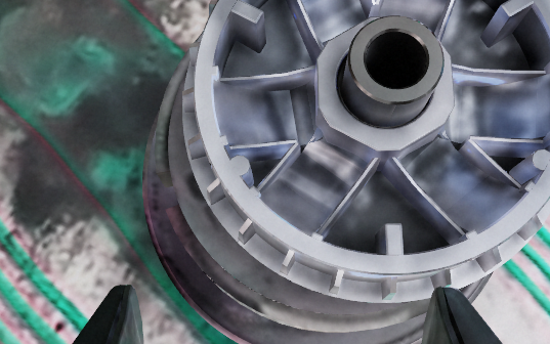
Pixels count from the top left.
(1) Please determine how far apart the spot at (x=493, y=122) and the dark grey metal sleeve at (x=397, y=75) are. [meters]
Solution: 0.031
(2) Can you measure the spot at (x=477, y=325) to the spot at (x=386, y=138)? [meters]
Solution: 0.089
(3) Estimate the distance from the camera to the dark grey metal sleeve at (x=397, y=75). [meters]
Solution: 0.196
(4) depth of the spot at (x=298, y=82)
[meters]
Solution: 0.201
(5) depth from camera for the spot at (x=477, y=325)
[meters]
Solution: 0.098
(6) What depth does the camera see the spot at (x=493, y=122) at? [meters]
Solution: 0.198
